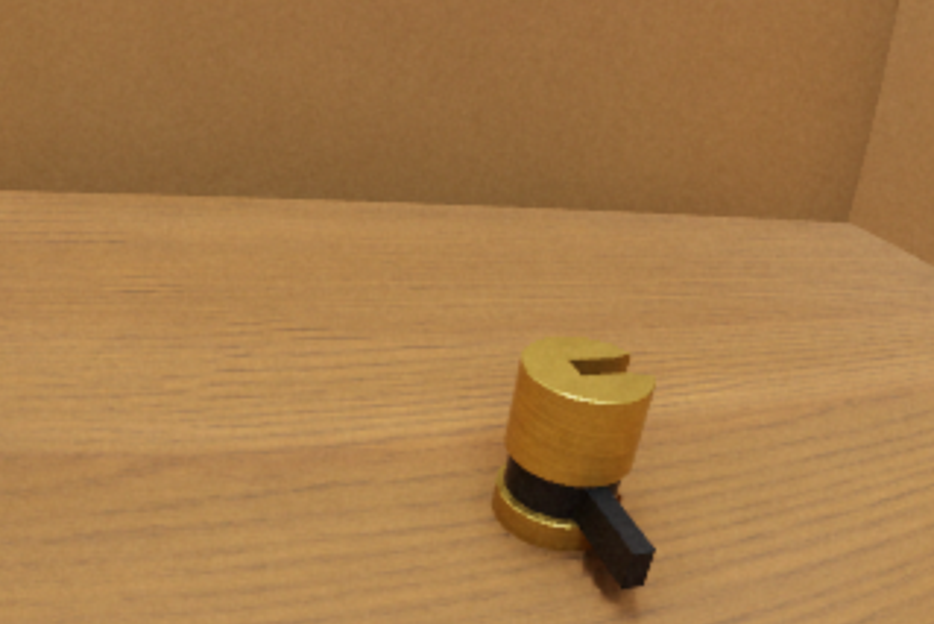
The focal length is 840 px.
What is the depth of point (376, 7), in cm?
34.5
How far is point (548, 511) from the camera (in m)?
0.165
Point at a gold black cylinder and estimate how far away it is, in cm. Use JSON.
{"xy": [595, 394], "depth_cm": 15.6}
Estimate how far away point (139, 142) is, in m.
0.328
